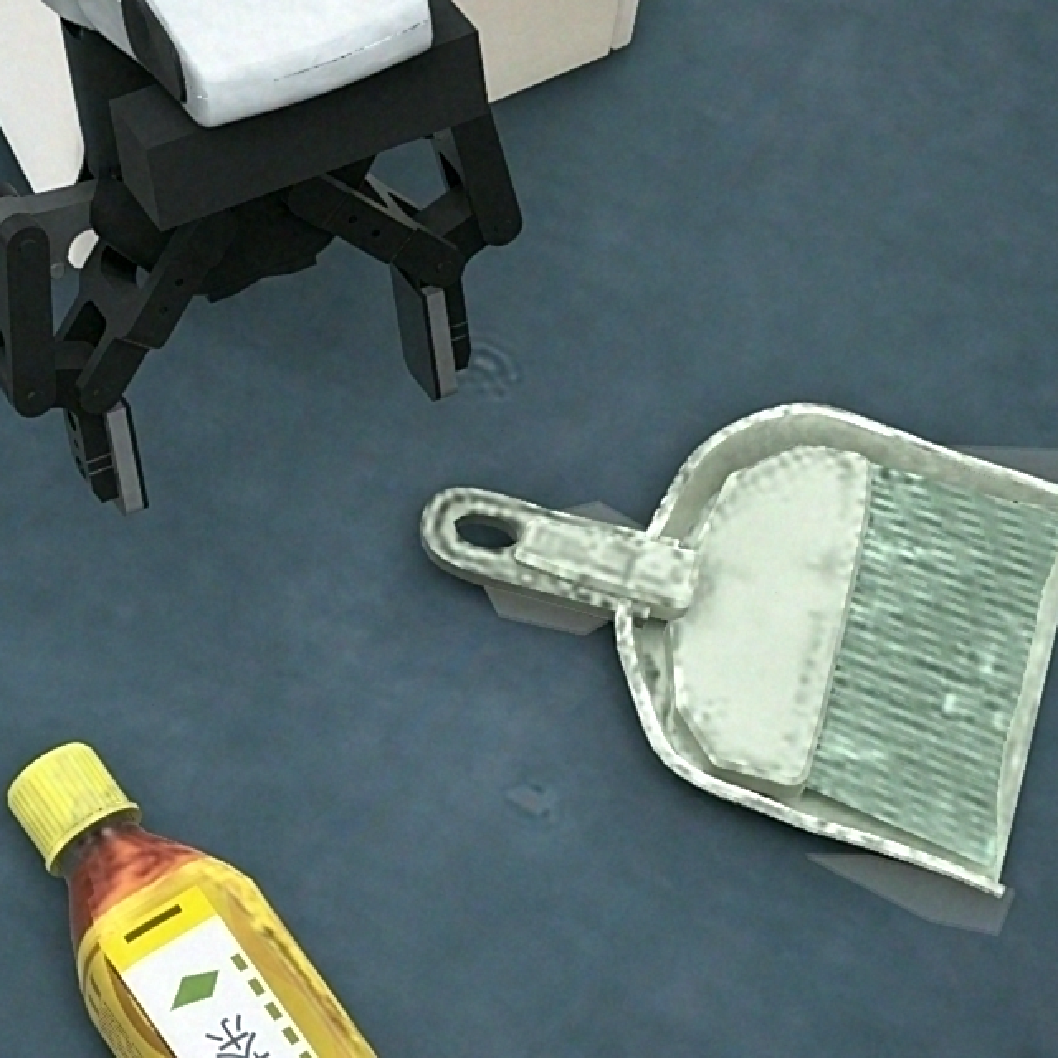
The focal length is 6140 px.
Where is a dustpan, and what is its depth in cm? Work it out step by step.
Location: (771, 668)
Endpoints: (486, 591), (1041, 694)
Size in the image = sqrt((1041 - 486)**2 + (694 - 591)**2) = 564 px
True size ~ 17.6 cm
Depth = focal length * true size / size in the image = 6140 * 17.6 / 564 = 191.6 cm
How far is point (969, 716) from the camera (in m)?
1.900
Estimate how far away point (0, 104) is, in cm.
197.5
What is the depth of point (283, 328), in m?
1.962
